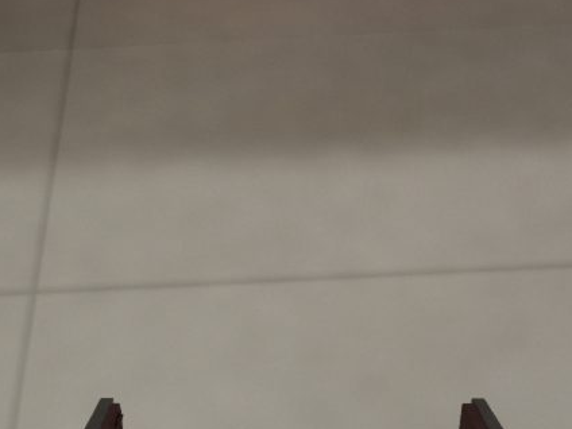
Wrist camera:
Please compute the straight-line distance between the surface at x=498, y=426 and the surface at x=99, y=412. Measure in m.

0.105

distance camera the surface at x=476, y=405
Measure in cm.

15.7

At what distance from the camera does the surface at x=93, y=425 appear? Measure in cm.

14.7

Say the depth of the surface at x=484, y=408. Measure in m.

0.156

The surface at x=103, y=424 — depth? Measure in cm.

14.8

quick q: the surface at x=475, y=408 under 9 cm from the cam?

no

